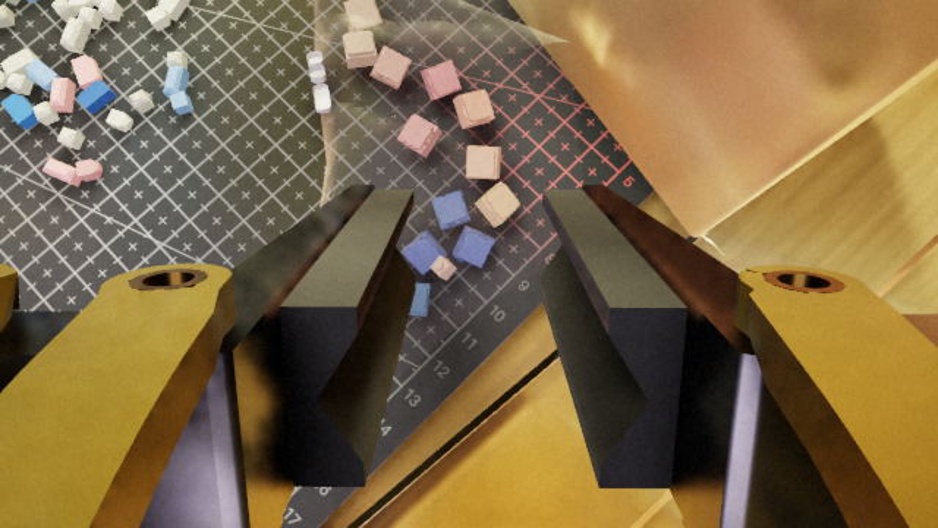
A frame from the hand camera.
The vertical component of the light blue brick at [179, 84]'s offset from the gripper axis, in the wrist image, is three centimetres up.
The forward distance from the fingertips along the approach axis to the pink brick at [84, 74] is six centimetres.
Distance from the claw tips to point [916, 253] is estimated at thirteen centimetres.
